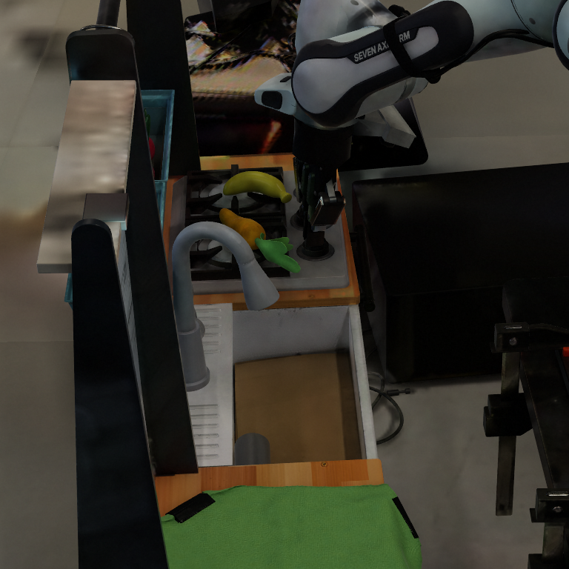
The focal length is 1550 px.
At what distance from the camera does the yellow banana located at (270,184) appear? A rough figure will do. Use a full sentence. Along the camera's viewing axis, the yellow banana located at (270,184) is 7 ft out.
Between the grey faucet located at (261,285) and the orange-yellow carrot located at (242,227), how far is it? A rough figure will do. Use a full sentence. Measured point to point, the orange-yellow carrot located at (242,227) and the grey faucet located at (261,285) are 1 ft apart.
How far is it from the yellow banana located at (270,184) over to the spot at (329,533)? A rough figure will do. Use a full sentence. From the yellow banana located at (270,184) to the spot at (329,533) it is 2 ft.
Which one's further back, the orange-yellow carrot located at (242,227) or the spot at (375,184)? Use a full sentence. Out of the orange-yellow carrot located at (242,227) and the spot at (375,184), the one further from the camera is the spot at (375,184).
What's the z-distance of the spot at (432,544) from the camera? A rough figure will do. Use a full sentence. The estimated depth of the spot at (432,544) from the camera is 8 ft.
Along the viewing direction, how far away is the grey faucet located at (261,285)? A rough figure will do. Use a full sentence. Seen from the camera, the grey faucet located at (261,285) lies at a depth of 6 ft.
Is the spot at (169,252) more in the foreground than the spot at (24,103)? Yep.
